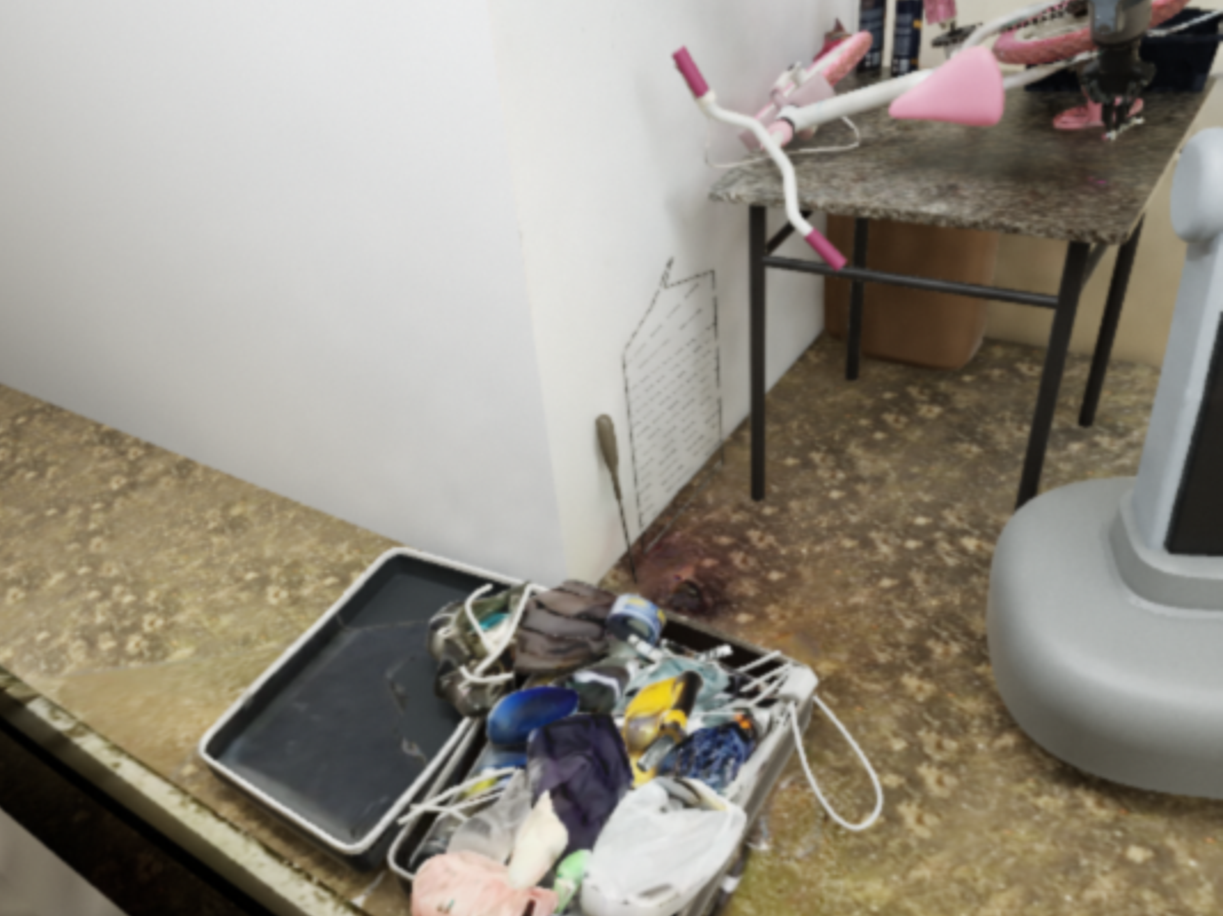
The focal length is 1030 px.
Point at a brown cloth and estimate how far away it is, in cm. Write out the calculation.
Position in the image: (580, 610)
Opposite edges: (517, 627), (606, 627)
Apparent size = 606 - 517 = 89 px
True size ~ 16.7 cm
Distance = focal length * true size / apparent size = 1030 * 16.7 / 89 = 193.3 cm
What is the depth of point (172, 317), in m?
2.47
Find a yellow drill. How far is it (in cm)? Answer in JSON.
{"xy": [667, 699], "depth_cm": 168.1}
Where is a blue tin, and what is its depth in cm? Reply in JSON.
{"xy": [637, 614], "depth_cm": 186.4}
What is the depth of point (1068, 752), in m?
1.58
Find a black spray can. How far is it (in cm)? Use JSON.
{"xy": [866, 67], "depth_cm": 213.3}
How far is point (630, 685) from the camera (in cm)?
177.8
